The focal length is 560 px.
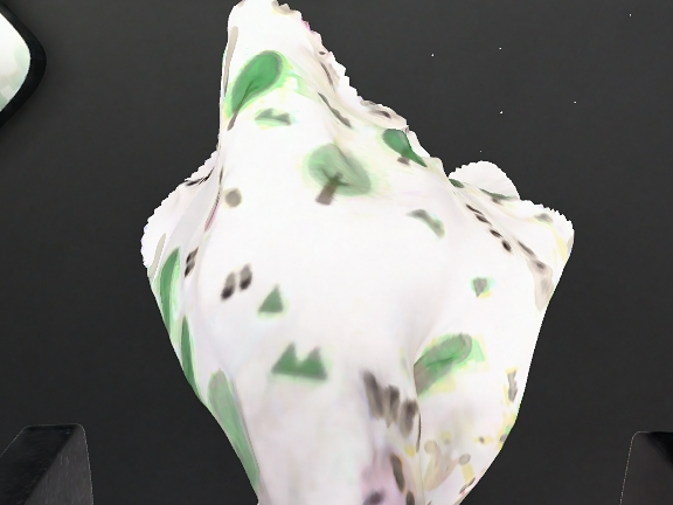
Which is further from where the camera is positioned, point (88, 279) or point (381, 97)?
point (88, 279)

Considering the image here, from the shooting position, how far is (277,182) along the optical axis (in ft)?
0.31

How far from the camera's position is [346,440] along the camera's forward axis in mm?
68

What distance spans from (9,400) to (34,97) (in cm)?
21.5

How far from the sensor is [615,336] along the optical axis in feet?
1.30

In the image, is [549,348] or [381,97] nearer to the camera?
[381,97]

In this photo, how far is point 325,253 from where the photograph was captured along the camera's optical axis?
3.33 inches

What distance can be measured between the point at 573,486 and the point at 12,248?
17.25 inches

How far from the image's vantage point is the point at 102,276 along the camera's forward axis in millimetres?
369

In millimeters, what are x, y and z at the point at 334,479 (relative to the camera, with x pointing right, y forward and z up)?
(0, 66, -27)

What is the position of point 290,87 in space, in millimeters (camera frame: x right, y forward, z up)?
(-10, 115, 34)

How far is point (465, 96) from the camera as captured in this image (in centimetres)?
34.9

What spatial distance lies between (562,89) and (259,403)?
0.34 meters

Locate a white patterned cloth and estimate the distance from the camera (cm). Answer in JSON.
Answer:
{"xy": [428, 297], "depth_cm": 8.9}

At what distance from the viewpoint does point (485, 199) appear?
146 millimetres

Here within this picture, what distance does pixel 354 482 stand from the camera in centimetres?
6.6

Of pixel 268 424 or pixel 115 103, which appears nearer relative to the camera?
pixel 268 424

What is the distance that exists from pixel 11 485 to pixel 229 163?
0.208 feet
